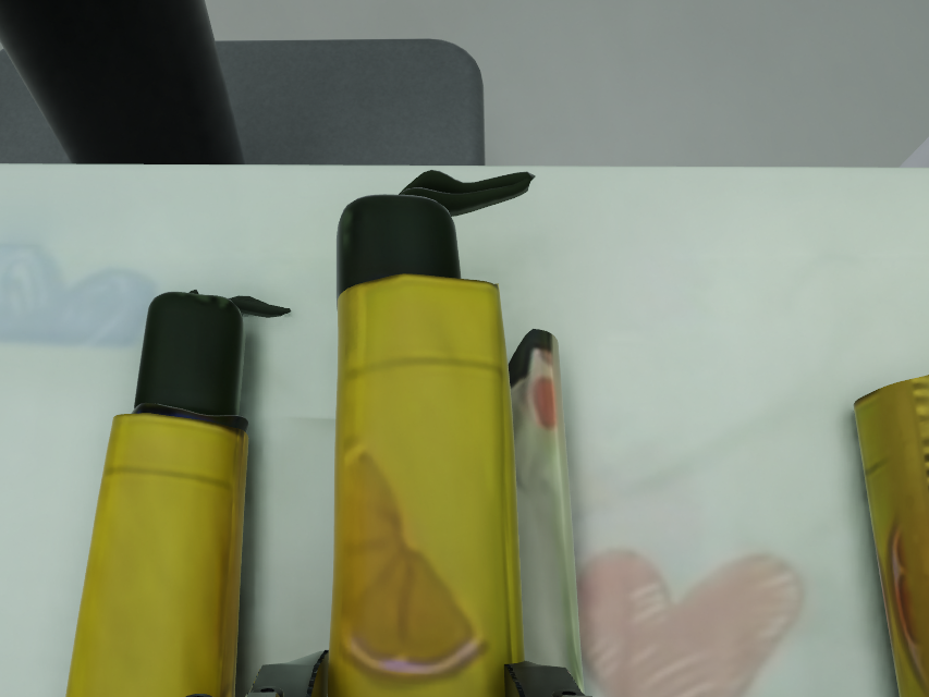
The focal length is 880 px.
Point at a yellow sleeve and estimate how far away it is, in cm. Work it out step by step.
Pixel: (410, 554)
Edge pixels: (334, 518), (518, 523)
Apparent size = √((518 − 334)² + (523 − 518)²) = 184 px
Physical size ≈ 4.5 cm
Depth = focal length × physical size ÷ apparent size = 880 × 4.5 ÷ 184 = 21.5 cm
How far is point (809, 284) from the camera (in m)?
0.344
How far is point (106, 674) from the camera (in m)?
0.271
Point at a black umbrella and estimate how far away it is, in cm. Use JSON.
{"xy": [196, 366], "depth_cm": 31.2}
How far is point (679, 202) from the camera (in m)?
0.357
